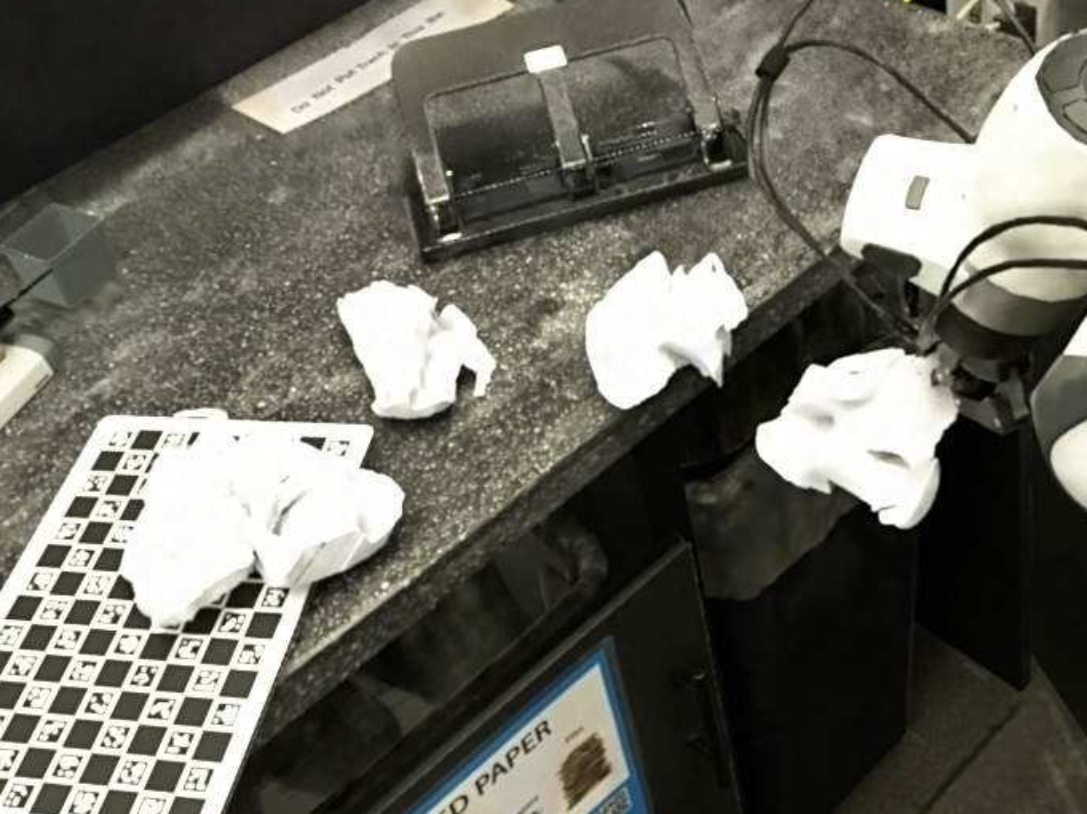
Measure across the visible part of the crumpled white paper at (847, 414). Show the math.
Real size ≈ 9.3 cm
Edge pixels: (790, 399), (939, 440)
Size in pixels = √((939 − 790)² + (440 − 399)²) = 155 px
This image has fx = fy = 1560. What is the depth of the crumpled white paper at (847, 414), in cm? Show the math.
Depth = focal length × real size ÷ size in pixels = 1560 × 9.3 ÷ 155 = 93.6 cm
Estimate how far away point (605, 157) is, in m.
1.193
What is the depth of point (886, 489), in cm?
92.1
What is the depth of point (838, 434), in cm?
93.1
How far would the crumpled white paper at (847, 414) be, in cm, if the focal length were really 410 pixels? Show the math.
Depth = focal length × real size ÷ size in pixels = 410 × 9.3 ÷ 155 = 24.6 cm
